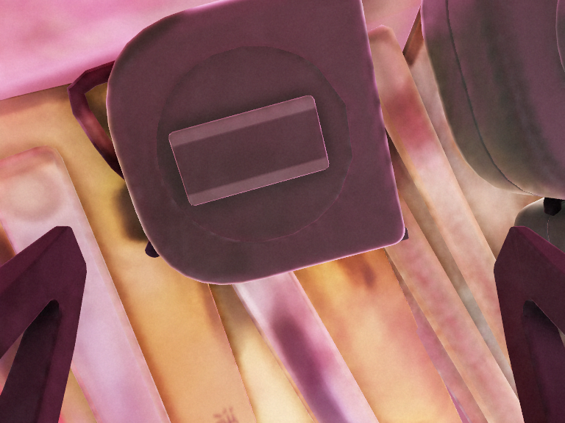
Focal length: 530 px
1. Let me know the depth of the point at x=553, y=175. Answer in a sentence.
The point at x=553, y=175 has a depth from the camera of 13.1 centimeters.
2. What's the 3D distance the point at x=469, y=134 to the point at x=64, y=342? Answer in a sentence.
The point at x=469, y=134 and the point at x=64, y=342 are 11.7 centimeters apart.
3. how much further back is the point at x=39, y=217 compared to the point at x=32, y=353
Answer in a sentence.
The point at x=39, y=217 is farther from the camera than the point at x=32, y=353 by 4.4 centimeters.
